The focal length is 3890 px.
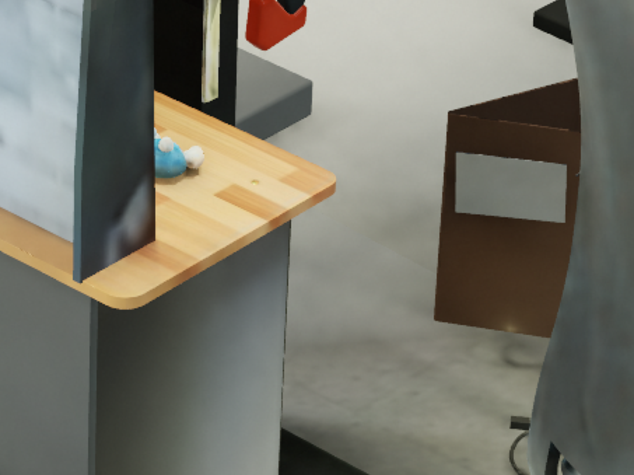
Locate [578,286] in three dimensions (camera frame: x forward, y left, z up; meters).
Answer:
(3.287, -0.221, -0.041)

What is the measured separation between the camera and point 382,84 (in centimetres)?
488.3

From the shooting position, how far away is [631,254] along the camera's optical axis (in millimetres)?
3178

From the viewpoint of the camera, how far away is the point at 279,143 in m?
4.746

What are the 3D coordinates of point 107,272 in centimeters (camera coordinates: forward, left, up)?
(337.6, 18.2, -3.0)

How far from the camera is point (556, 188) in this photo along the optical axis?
4292mm

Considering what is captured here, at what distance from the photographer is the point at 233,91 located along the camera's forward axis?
157.55 inches

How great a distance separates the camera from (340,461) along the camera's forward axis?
4114 millimetres

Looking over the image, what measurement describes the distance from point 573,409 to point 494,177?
102.9 centimetres

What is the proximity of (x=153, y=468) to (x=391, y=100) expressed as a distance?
1379 mm

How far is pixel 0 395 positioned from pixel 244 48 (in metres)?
1.487

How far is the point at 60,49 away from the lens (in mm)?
3321

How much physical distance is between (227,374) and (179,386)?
0.069 m

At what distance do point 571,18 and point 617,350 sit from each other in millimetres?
298

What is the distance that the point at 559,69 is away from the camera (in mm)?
4938

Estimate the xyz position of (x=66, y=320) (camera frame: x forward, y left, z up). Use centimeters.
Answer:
(342.2, 22.0, -7.3)

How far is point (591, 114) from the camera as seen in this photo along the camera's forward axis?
3169 mm
